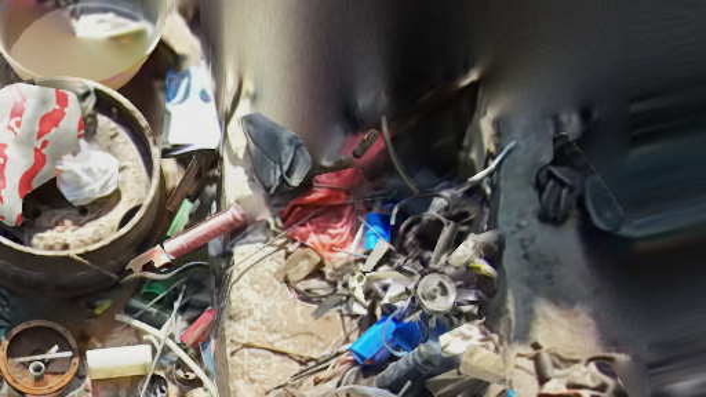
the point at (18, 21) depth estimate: 483 centimeters
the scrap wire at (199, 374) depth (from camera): 445 centimeters
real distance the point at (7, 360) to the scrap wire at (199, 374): 37 centimeters
